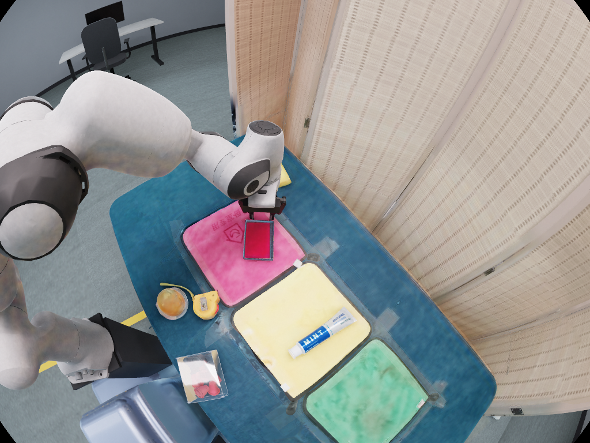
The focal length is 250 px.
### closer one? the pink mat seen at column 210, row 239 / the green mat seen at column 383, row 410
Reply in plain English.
The green mat.

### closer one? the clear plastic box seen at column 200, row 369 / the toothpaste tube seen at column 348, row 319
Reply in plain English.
The clear plastic box.

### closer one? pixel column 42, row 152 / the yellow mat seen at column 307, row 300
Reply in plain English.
Pixel column 42, row 152.

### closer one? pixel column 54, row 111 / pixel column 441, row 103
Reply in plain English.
Pixel column 54, row 111.

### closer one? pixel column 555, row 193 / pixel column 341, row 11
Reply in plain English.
Pixel column 555, row 193.

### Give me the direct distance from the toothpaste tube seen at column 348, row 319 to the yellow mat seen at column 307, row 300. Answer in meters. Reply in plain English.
Straight line: 0.124 metres.

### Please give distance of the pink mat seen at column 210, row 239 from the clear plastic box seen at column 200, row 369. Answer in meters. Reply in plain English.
Straight line: 0.379 metres.

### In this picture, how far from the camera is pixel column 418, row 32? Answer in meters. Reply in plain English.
The depth is 0.504 metres.

